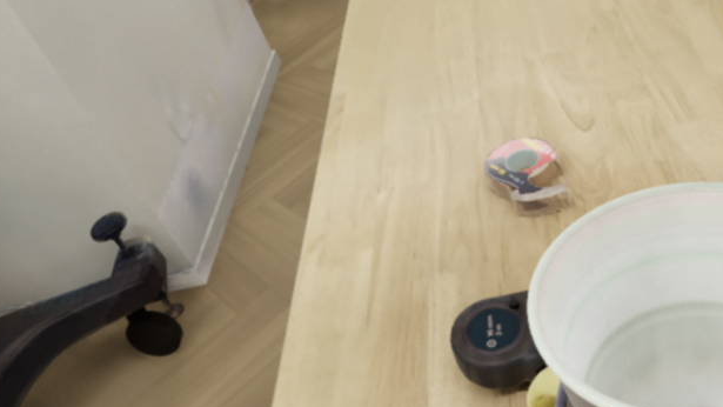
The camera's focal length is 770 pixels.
Operator: what depth is point (221, 89) at
Tell me briefly.
Robot: Approximately 216.7 cm.
Operator: How do the tape dispenser at pixel (530, 201) and point (606, 54) compare, which is closer to the camera? Answer in a sentence.
Robot: I'd say the tape dispenser at pixel (530, 201).
Operator: Give me the range from the camera to point (278, 271). Answer in a sentence.
Robot: That's 178.8 cm.
Operator: Estimate the camera's range to point (484, 82). Tell me briefly.
Robot: Estimated at 79.8 cm.
Operator: what's the gap in depth from point (694, 402) to point (185, 75)
Tell me briefly.
Robot: Looks like 167.5 cm.
Operator: Under 37 cm from the camera, point (342, 112)? True or false?
Robot: False.
